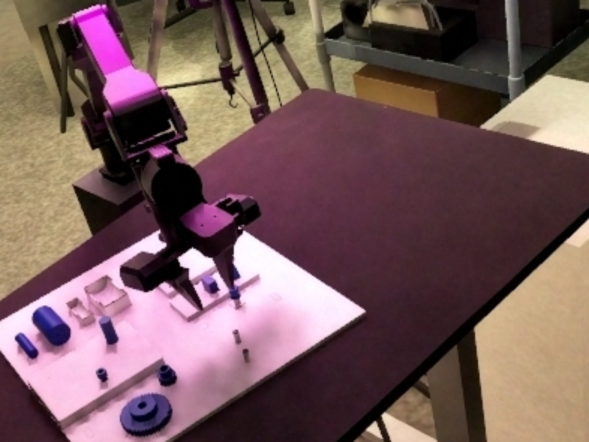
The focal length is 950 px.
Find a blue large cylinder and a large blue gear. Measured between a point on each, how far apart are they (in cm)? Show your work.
Blue large cylinder: pixel (42, 322), depth: about 127.6 cm
Large blue gear: pixel (152, 408), depth: about 110.2 cm
Difference in the image plane: about 17.7 cm
Depth difference = 127.6 - 110.2 = 17.4 cm
Straight-line distance = sqrt(difference in the image plane^2 + depth difference^2) = sqrt(17.7^2 + 17.4^2) = 24.8 cm
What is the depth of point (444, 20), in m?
2.50
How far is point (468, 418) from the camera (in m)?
1.75
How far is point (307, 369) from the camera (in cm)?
112.3
